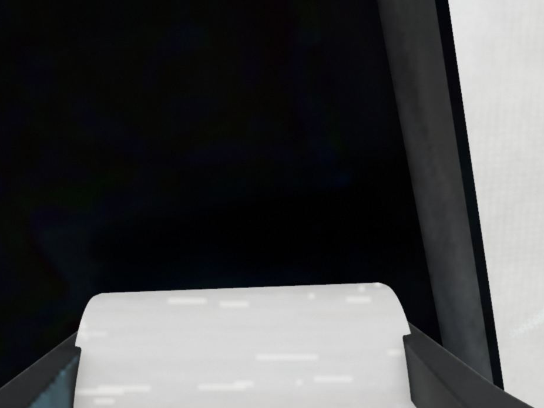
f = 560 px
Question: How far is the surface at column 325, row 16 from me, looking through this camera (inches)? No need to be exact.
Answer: Roughly 5in.

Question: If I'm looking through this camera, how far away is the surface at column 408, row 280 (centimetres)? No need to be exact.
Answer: I'd say 15cm.

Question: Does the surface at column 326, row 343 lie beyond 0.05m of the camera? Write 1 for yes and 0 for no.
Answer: 1

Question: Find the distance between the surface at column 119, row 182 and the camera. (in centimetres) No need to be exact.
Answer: I'd estimate 13cm.

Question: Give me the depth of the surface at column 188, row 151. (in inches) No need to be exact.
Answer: Estimated at 5in.

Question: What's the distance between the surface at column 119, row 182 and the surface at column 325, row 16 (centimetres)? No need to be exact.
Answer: roughly 6cm

